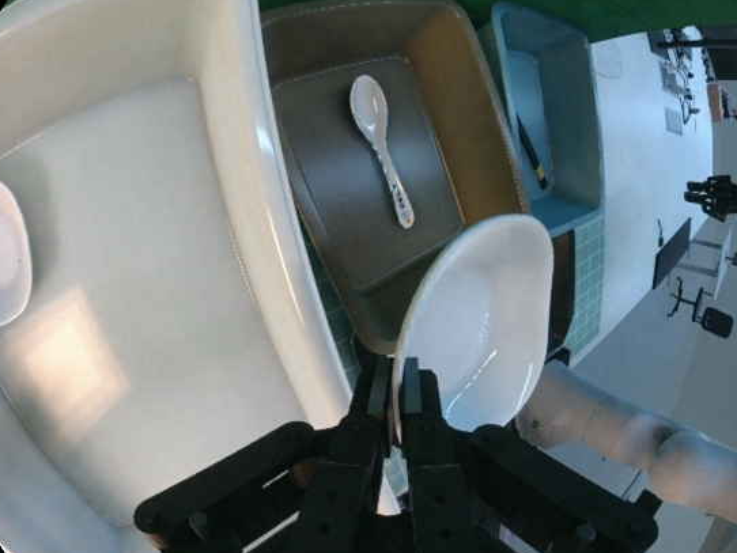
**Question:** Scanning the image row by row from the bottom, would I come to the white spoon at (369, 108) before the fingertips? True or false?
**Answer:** False.

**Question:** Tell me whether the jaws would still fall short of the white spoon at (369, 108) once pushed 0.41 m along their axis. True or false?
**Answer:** False.

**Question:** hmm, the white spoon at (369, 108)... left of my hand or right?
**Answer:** Left.

